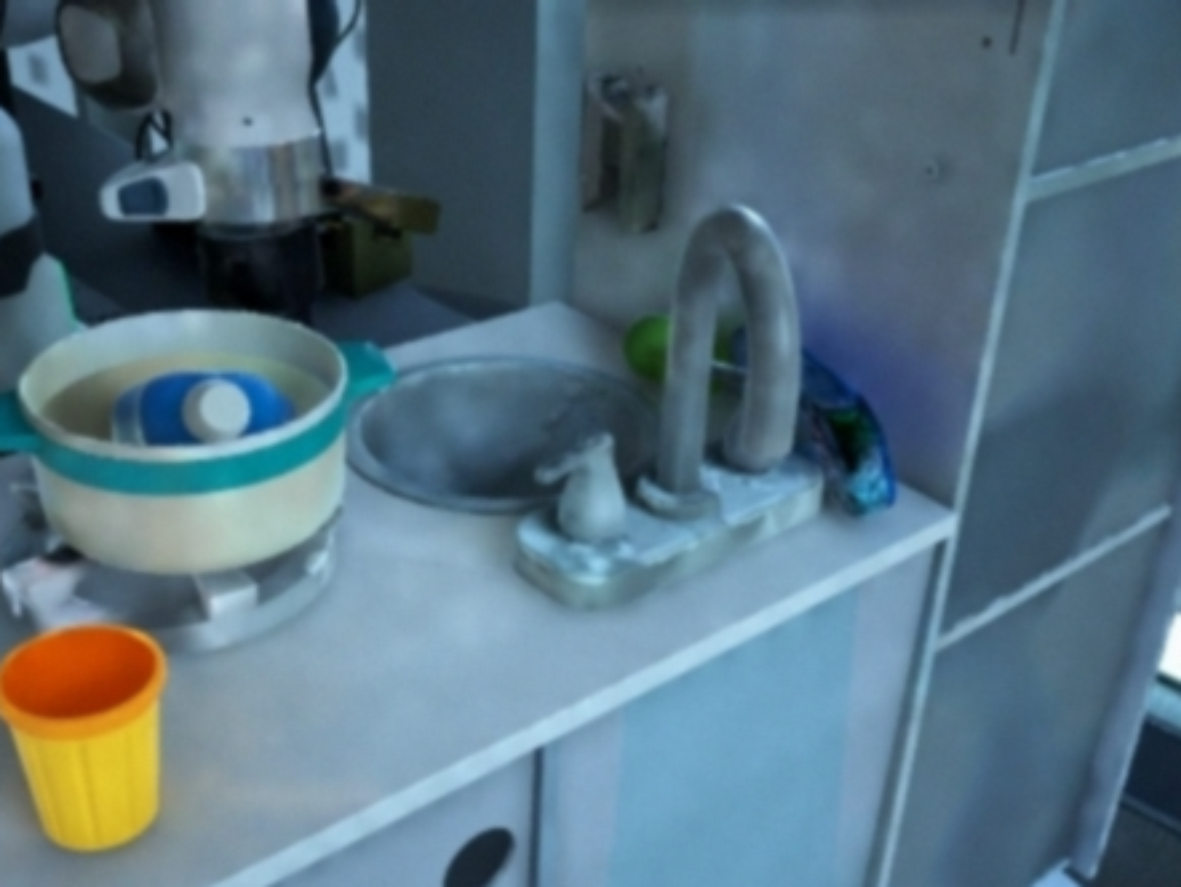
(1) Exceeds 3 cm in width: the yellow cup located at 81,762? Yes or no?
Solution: Yes.
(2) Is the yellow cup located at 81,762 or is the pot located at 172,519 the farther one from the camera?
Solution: The pot.
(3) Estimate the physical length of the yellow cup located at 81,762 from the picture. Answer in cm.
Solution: 7.1 cm.
